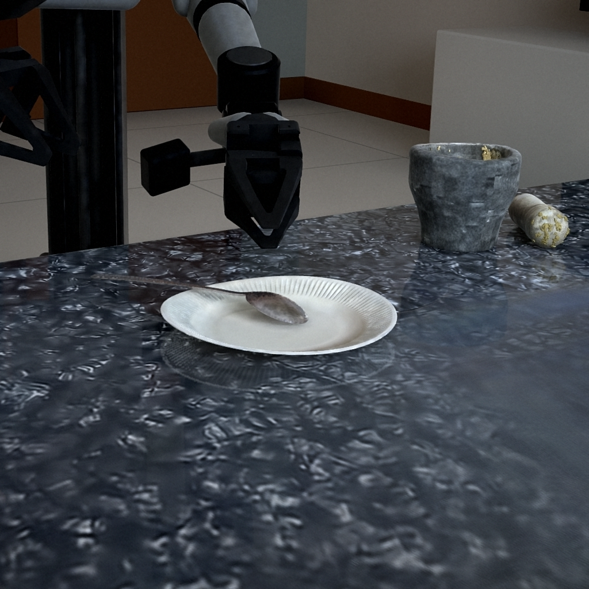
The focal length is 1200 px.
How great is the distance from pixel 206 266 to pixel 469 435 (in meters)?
0.401

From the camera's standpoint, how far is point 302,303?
0.990m

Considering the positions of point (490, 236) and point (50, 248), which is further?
point (50, 248)

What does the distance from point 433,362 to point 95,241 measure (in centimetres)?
83.4

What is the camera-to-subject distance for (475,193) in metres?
1.126

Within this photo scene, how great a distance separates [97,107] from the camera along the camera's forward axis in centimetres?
156.0

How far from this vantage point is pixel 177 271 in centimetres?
107.5

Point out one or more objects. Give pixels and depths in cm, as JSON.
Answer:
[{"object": "beige stone pestle", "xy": [534, 213], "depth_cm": 117.9}, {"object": "long metal spoon", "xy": [276, 310], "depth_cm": 93.6}, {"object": "dark grey stone mortar", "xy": [455, 206], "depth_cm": 113.6}]

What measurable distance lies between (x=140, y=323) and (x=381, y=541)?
0.369 m

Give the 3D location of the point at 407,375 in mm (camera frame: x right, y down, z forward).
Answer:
(81, 58, 853)

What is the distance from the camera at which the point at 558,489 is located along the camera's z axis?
0.692 meters

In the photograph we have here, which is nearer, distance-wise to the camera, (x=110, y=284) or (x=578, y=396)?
(x=578, y=396)

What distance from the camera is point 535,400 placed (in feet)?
2.682

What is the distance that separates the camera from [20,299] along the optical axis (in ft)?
3.239

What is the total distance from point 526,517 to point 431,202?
53.2 cm

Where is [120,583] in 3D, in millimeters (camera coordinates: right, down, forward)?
(-85, 141, 584)

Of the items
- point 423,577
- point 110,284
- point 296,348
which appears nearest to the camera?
point 423,577

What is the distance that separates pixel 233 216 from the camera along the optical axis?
1075 millimetres
